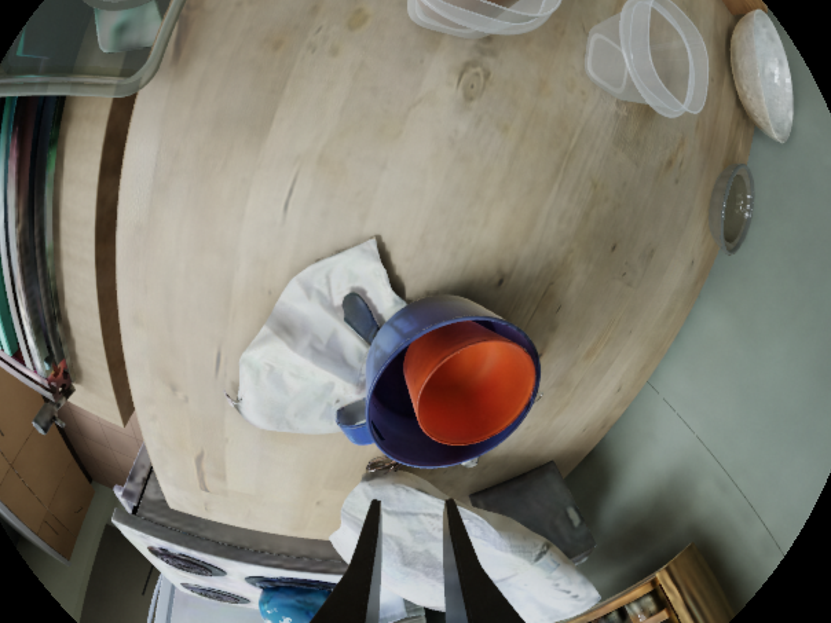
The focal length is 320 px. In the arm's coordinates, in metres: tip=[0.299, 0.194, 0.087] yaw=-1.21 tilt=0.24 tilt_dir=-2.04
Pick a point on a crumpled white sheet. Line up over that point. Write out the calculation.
Crumpled white sheet: pixel (293, 344)
Where the gripper would land: (381, 347)
Gap right in the image ≈ -0.053 m
Gap up in the image ≈ 0.000 m
Image right, in the arm's axes = (cos(yaw), sin(yaw)) = (cos(-1.21), sin(-1.21)) = (0.353, -0.936)
Image up, in the arm's axes = (-sin(yaw), cos(yaw)) = (0.936, 0.353)
Move = gap right × image right + gap up × image up = -0.053 × (0.353, -0.936) + 0.000 × (0.936, 0.353) = (-0.019, 0.050) m
Target = tip + move = (0.299, 0.194) + (-0.019, 0.050) = (0.280, 0.244) m
Length of the move = √((-0.019)² + 0.050²) = 0.053 m
Already lined up (within 0.02 m)? 0.053 ≥ 0.02, so no
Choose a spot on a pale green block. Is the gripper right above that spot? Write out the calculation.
Pale green block: pixel (147, 36)
Where the gripper would land: (381, 347)
Gap right in the image ≈ -0.168 m
Gap up in the image ≈ 0.221 m
Image right, in the arm's axes = (cos(yaw), sin(yaw)) = (cos(-1.21), sin(-1.21)) = (0.353, -0.936)
Image up, in the arm's axes = (-sin(yaw), cos(yaw)) = (0.936, 0.353)
Move = gap right × image right + gap up × image up = -0.168 × (0.353, -0.936) + 0.221 × (0.936, 0.353) = (0.148, 0.235) m
Target = tip + move = (0.299, 0.194) + (0.148, 0.235) = (0.447, 0.429) m
Length of the move = √(0.148² + 0.235²) = 0.278 m
Lined up (within 0.02 m)? 0.278 ≥ 0.02, so no
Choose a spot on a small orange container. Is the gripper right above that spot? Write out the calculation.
Small orange container: pixel (465, 380)
Where the gripper would land: (381, 347)
Gap right in the image ≈ 0.060 m
Gap up in the image ≈ -0.045 m
Image right, in the arm's axes = (cos(yaw), sin(yaw)) = (cos(-1.21), sin(-1.21)) = (0.353, -0.936)
Image up, in the arm's axes = (-sin(yaw), cos(yaw)) = (0.936, 0.353)
Move = gap right × image right + gap up × image up = 0.060 × (0.353, -0.936) + (-0.045) × (0.936, 0.353) = (-0.021, -0.072) m
Target = tip + move = (0.299, 0.194) + (-0.021, -0.072) = (0.278, 0.122) m
Length of the move = √((-0.021)² + (-0.072)²) = 0.075 m
Lined up (within 0.02 m)? 0.075 ≥ 0.02, so no
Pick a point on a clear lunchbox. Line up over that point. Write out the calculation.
Clear lunchbox: pixel (673, 77)
Where the gripper would land: (381, 347)
Gap right in the image ≈ 0.183 m
Gap up in the image ≈ 0.179 m
Image right, in the arm's axes = (cos(yaw), sin(yaw)) = (cos(-1.21), sin(-1.21)) = (0.353, -0.936)
Image up, in the arm's axes = (-sin(yaw), cos(yaw)) = (0.936, 0.353)
Move = gap right × image right + gap up × image up = 0.183 × (0.353, -0.936) + 0.179 × (0.936, 0.353) = (0.232, -0.108) m
Target = tip + move = (0.299, 0.194) + (0.232, -0.108) = (0.531, 0.086) m
Length of the move = √(0.232² + (-0.108)²) = 0.256 m
Already lined up (within 0.02 m)? 0.256 ≥ 0.02, so no
